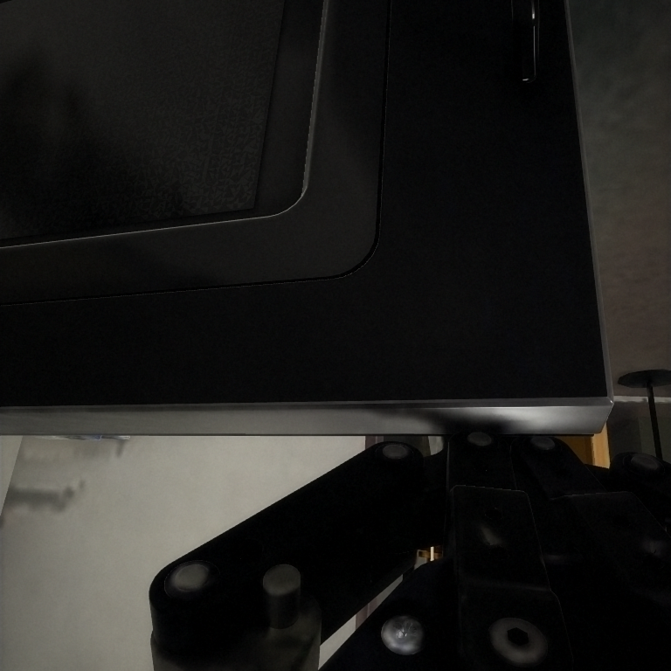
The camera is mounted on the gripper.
Please tell me the depth of the spot at pixel (414, 385) as seen from the camera. (Unit: mm) Use a full sentence.
Looking through the camera, the spot at pixel (414, 385) is about 112 mm away.
Tell me: the spot at pixel (599, 620) or the spot at pixel (490, 310), which is nearer the camera? Use a full sentence.
Of the spot at pixel (599, 620) and the spot at pixel (490, 310), the shallower in depth is the spot at pixel (599, 620).
Estimate the camera's range to the spot at pixel (521, 578). (Unit: mm) Use a full sentence.
The spot at pixel (521, 578) is at a depth of 79 mm.
distance from camera to the spot at pixel (215, 439)? (Unit: mm) Use a full sentence.
The spot at pixel (215, 439) appears at a camera distance of 915 mm.
How far back from the lens is the spot at pixel (446, 191)? (Unit: mm) Use a full sentence.
In camera coordinates, the spot at pixel (446, 191) has a depth of 127 mm.
